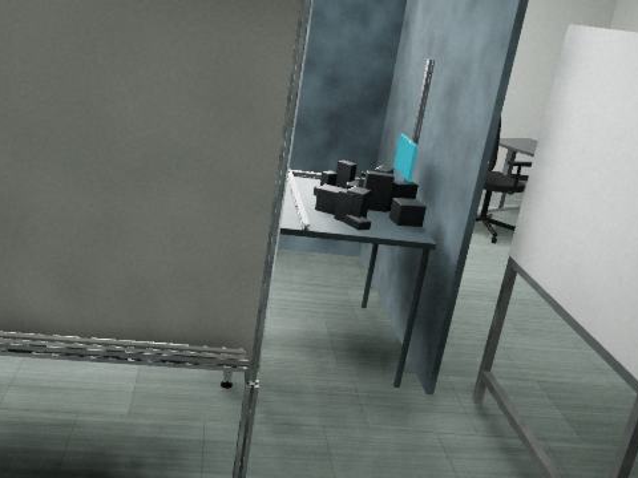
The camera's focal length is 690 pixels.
Of the two, point [4, 461] and point [258, 178], the farther is point [4, 461].
The distance from the camera to point [226, 136] comes out to 5.4 feet.
Point [117, 315] sits 5.8 feet from the camera.
Straight-line distance, point [283, 365] to point [161, 41]: 6.8 feet.
Relative to the camera, point [283, 365] sits at a depth of 10.9 feet.
From the lens, point [237, 190] is about 5.5 feet away.
A straight line from point [258, 178] to point [237, 190] would be 0.2 feet long.
The depth of point [161, 41] is 5.1 feet.
